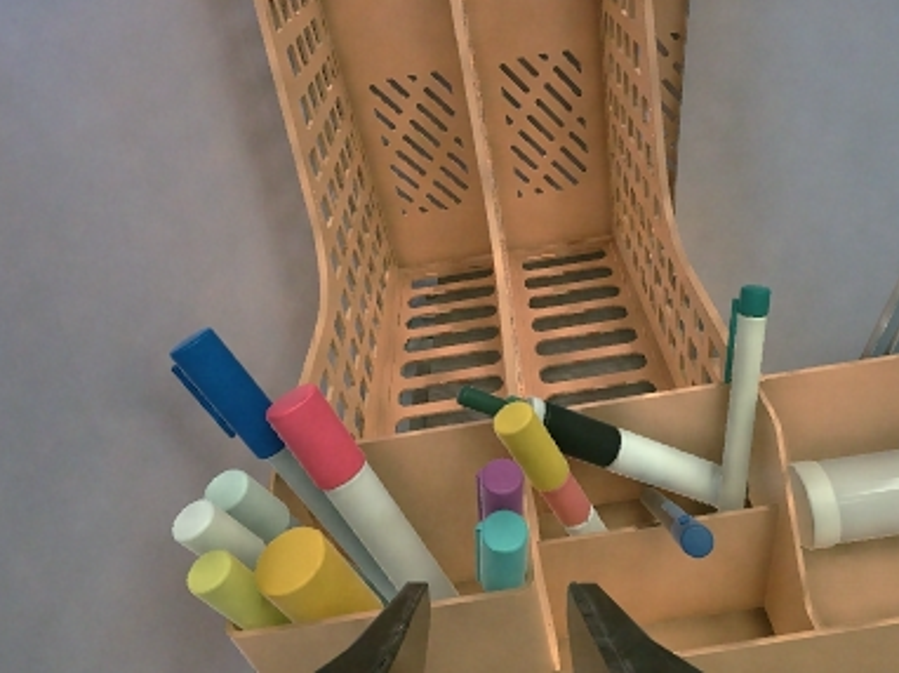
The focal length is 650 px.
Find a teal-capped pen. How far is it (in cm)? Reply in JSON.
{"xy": [511, 549], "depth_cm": 15.5}
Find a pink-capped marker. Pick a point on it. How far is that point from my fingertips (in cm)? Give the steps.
Where the fingertips would meet: pixel (504, 573), depth ≈ 13.7 cm
Pink-capped marker: pixel (405, 563), depth ≈ 21.7 cm
Forward = object depth - fingertip depth = 21.7 - 13.7 = 8.0 cm
Right of the fingertips ≈ -3.6 cm
Down from the fingertips ≈ 2.7 cm
Distance = √(forward² + right² + down²) = √(8.0² + (-3.6)² + 2.7²) = 9.2 cm
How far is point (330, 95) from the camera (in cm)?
35.8
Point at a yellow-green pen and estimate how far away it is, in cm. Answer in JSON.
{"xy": [224, 591], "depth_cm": 15.5}
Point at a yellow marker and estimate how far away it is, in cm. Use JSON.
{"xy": [300, 551], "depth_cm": 16.6}
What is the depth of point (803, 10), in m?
0.261
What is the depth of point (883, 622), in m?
0.193
